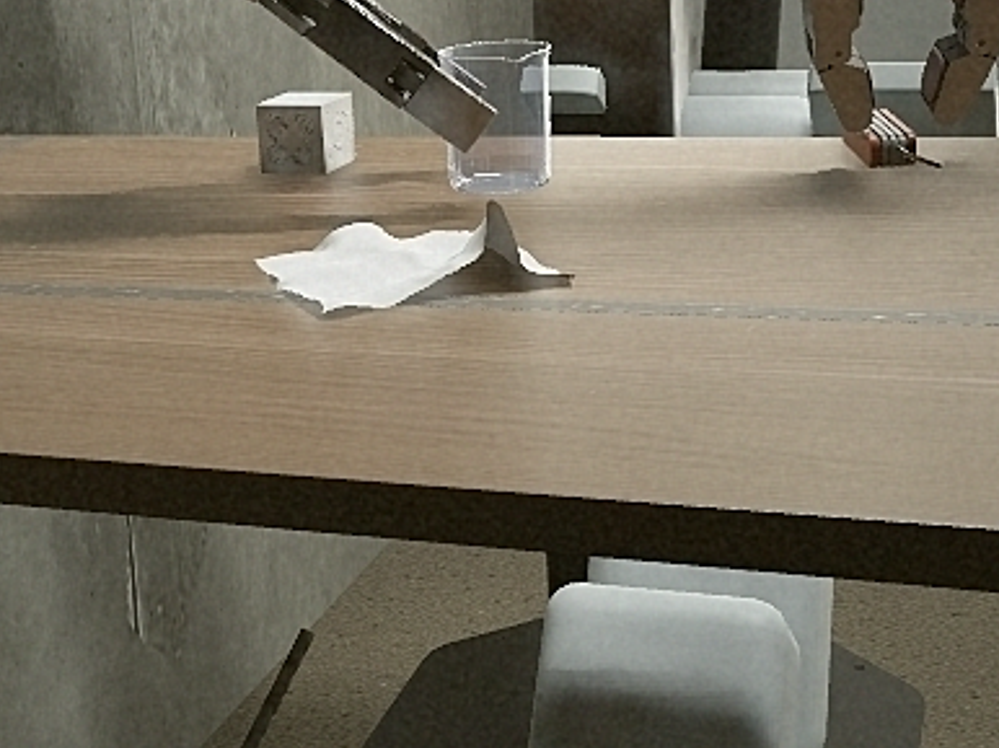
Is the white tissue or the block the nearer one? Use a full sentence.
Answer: Checking the white tissue against the block, the one with less depth is the white tissue.
